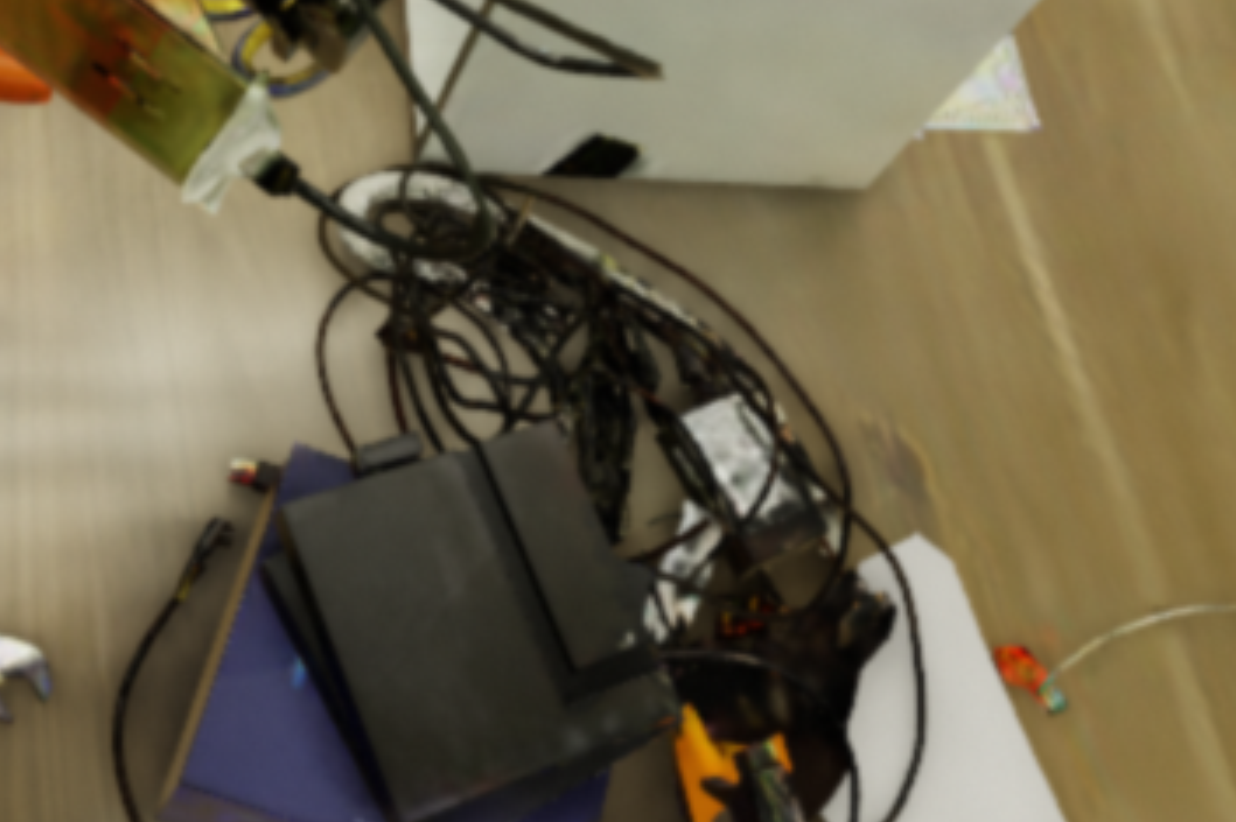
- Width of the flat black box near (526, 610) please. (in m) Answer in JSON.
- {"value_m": 0.148}
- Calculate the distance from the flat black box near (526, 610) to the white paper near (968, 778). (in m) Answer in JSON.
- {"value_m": 0.299}
